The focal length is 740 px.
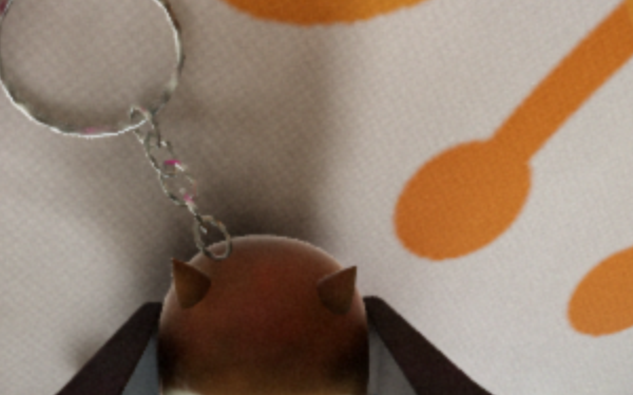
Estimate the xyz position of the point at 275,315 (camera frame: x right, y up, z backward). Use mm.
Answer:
(-5, -15, -97)

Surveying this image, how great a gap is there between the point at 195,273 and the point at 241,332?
0.41 inches

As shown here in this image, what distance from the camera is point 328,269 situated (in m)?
0.106

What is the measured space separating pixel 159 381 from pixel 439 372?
41 mm

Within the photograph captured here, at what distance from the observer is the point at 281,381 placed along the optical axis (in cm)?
9.5

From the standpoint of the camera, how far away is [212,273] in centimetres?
10.2

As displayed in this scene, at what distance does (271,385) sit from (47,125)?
0.046 metres

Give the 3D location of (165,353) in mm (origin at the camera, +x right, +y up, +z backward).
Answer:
(-21, -21, -100)

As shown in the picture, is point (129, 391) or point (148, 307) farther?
point (148, 307)

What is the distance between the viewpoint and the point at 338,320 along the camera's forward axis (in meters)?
0.100

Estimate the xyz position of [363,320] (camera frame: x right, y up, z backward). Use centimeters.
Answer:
(0.7, -1.7, -10.6)

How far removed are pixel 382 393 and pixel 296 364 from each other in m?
0.012

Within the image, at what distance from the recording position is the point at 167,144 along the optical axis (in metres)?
0.103

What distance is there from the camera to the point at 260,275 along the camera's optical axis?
100mm

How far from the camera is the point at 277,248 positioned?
10.6cm

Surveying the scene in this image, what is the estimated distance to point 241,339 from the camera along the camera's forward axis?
0.095 metres

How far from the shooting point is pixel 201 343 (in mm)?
96
